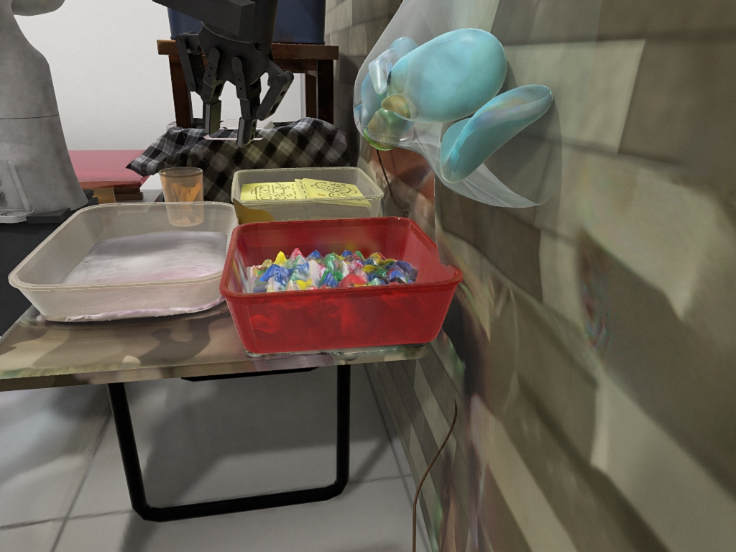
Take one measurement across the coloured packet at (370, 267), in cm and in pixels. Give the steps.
Actual span ≈ 5.8 cm
Opposite edges: (347, 267), (403, 269)
Span in the image = sqrt((403 - 347)^2 + (269 - 267)^2) = 56 px
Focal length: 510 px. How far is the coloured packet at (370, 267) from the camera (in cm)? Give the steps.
Depth = focal length * actual span / span in the image = 510 * 5.8 / 56 = 52.8 cm
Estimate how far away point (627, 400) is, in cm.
24.2
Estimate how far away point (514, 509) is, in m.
0.347
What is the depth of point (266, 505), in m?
0.592
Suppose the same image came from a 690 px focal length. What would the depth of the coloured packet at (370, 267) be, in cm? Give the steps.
Depth = focal length * actual span / span in the image = 690 * 5.8 / 56 = 71.5 cm
